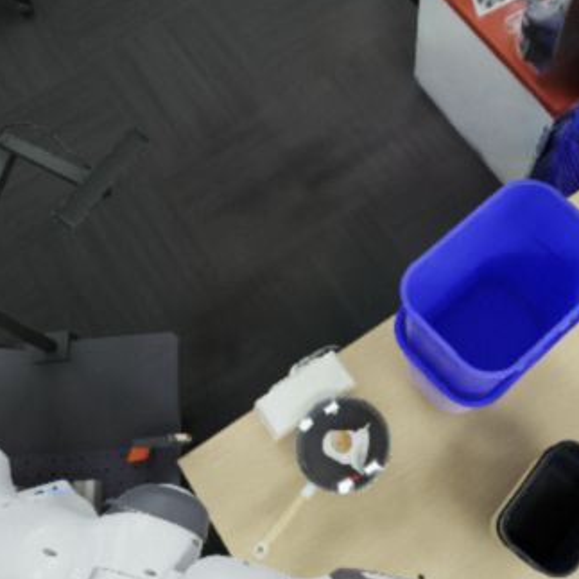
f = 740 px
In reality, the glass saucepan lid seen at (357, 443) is 0.6 feet wide.
